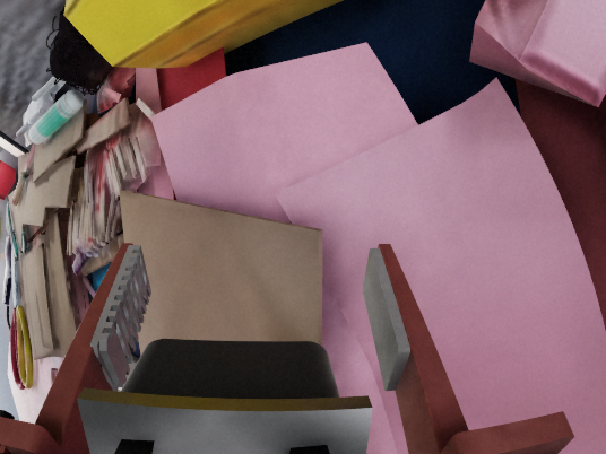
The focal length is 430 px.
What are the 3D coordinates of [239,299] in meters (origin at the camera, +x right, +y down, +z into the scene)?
(-0.031, 0.036, 0.208)

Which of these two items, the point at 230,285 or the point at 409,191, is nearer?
the point at 409,191

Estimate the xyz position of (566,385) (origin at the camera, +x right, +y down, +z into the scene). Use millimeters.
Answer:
(99, 59, 133)

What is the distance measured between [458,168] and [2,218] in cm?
87.5

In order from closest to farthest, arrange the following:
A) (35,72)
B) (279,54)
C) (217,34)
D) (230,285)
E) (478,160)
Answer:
(478,160)
(230,285)
(217,34)
(279,54)
(35,72)

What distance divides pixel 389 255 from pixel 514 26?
7.8 centimetres

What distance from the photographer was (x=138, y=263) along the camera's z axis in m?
0.12

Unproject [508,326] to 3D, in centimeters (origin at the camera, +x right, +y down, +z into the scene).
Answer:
(7.7, 3.8, 14.7)

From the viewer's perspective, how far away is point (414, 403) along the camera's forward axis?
0.09 meters

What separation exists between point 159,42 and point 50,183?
271 millimetres

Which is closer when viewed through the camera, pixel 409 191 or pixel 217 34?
pixel 409 191

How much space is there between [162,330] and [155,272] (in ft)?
0.14

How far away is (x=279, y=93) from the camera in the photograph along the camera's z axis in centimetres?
17.2

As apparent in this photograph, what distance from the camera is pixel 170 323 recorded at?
0.26 meters

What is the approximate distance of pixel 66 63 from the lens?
1.179ft

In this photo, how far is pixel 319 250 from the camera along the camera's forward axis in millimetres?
168

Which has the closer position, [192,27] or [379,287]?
[379,287]

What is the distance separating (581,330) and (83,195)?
1.359 feet

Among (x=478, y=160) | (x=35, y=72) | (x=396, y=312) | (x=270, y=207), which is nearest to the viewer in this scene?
(x=396, y=312)

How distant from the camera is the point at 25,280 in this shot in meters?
0.49

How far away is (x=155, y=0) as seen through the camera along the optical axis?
0.20 metres

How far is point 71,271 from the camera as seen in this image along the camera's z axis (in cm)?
41.5

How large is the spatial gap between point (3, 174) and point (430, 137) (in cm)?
75.7
